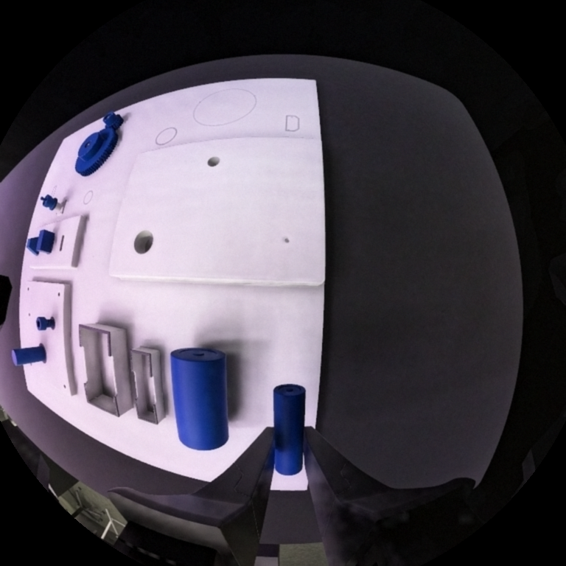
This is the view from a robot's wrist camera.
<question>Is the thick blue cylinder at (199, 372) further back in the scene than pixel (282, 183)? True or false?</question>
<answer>false</answer>
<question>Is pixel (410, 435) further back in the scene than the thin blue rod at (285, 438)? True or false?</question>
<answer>true</answer>
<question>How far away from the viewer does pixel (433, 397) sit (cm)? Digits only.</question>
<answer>13.1</answer>
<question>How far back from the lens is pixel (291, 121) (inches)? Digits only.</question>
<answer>5.8</answer>
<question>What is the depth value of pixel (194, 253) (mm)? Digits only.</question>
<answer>122</answer>
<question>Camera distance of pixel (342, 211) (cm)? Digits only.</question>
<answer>14.5</answer>
